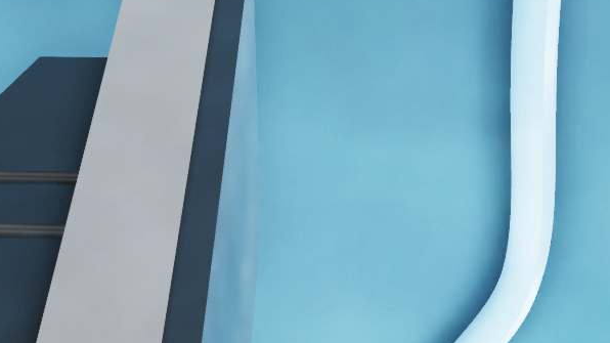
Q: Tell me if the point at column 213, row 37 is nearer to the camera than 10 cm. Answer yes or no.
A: Yes.
